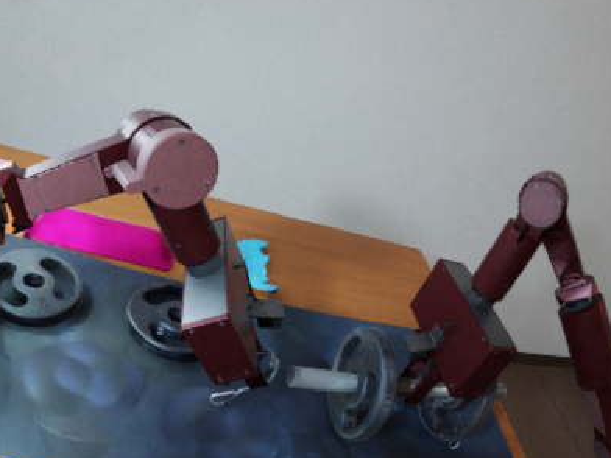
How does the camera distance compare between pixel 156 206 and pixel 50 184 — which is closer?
pixel 50 184

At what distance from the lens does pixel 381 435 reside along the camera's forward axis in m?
0.625

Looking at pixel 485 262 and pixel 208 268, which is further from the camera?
pixel 485 262

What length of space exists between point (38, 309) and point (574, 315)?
653 mm

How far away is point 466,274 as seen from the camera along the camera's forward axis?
591 millimetres

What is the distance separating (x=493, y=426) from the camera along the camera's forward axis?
0.716 m

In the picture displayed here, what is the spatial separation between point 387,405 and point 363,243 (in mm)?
584

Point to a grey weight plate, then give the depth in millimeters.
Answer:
(35, 299), 550 millimeters

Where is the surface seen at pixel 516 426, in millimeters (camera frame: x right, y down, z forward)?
(947, 866, 1853)

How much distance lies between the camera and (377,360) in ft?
1.793

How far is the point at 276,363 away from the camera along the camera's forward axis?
0.532 metres

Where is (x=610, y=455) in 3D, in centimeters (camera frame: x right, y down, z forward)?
(39.4, 28.7, 47.7)

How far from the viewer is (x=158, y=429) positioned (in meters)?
0.504

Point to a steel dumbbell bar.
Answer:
(329, 379)

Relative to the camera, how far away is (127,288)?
2.209ft

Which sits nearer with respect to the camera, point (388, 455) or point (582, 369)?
point (582, 369)

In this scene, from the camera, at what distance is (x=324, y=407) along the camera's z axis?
634 mm

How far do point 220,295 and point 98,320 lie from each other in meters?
0.289

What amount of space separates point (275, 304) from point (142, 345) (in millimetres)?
215
